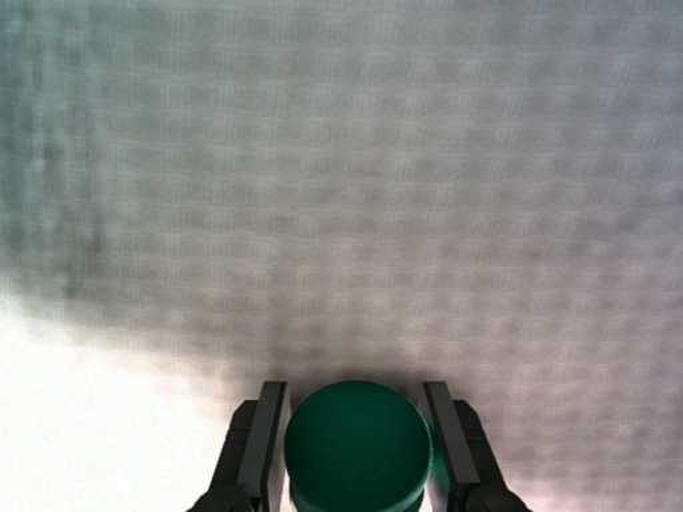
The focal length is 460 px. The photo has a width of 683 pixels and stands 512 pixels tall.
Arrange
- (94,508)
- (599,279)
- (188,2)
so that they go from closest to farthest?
1. (188,2)
2. (599,279)
3. (94,508)

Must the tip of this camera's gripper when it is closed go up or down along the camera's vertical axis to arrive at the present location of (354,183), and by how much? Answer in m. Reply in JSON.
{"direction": "up", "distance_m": 0.065}

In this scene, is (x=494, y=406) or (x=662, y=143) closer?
(x=662, y=143)

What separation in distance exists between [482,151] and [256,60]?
0.06 meters

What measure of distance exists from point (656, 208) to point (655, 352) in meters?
0.04

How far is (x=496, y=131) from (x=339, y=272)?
52mm

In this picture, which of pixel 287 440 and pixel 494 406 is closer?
pixel 287 440

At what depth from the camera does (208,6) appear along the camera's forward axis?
3.88 inches

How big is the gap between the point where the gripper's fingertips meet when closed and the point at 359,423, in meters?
0.01

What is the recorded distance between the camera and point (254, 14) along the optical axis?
9.9 cm

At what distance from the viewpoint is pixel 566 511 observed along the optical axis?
0.510 ft

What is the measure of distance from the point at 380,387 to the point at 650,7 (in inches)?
4.37

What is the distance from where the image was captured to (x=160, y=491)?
0.496ft

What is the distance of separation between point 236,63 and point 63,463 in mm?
135

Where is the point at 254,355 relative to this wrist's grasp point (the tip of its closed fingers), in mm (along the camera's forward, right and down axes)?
(1, -29, -18)

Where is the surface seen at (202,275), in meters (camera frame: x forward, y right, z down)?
(0.122, -0.037, 0.005)

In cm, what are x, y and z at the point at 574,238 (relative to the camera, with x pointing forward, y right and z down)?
(11.9, 6.0, -0.5)

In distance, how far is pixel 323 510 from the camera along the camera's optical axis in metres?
0.10

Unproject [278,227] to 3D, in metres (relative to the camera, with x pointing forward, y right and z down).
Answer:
(0.117, -0.016, -0.007)

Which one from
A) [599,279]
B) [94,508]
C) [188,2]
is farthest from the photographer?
[94,508]

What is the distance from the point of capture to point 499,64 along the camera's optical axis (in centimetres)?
10.3

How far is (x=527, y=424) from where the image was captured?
0.464 ft

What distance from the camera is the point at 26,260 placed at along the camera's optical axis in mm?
120

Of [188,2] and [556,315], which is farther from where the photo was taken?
[556,315]

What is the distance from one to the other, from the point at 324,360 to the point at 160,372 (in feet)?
0.16

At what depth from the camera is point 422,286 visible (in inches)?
4.87

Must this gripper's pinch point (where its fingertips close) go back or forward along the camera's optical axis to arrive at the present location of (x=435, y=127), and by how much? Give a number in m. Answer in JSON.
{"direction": "back", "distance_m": 0.023}
